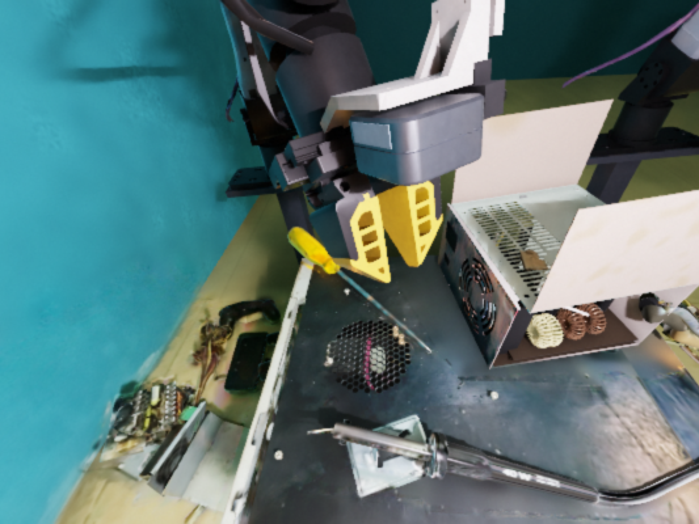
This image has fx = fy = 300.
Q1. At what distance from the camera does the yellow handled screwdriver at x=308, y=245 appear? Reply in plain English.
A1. I'd say 38.7 centimetres.

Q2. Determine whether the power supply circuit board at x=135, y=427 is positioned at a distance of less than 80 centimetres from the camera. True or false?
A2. true

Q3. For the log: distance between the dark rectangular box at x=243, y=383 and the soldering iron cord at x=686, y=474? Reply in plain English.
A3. Close to 72.6 centimetres.

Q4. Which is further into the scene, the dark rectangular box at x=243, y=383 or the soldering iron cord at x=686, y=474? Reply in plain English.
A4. the dark rectangular box

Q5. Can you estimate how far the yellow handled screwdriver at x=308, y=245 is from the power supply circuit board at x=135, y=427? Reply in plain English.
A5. Just about 54.4 centimetres.

